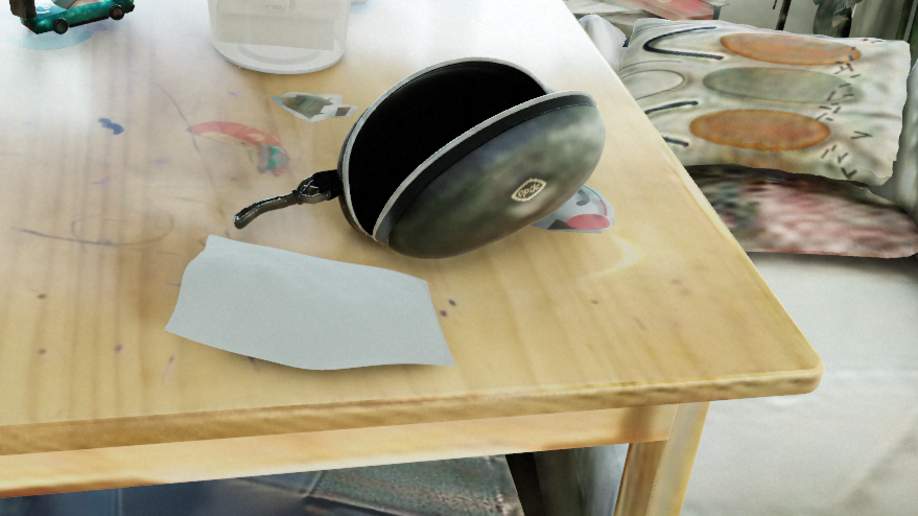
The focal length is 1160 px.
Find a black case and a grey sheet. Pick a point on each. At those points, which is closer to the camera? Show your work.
Black case: at (394, 180), depth ≈ 64.3 cm
Grey sheet: at (353, 324), depth ≈ 52.4 cm
Depths: 52.4 < 64.3
Closer to the camera: grey sheet
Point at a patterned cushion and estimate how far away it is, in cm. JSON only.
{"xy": [686, 94], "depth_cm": 175.2}
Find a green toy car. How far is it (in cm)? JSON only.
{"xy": [95, 7], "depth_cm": 74.9}
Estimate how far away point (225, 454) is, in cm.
55.4
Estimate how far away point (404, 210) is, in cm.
56.5
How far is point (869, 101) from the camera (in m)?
1.749
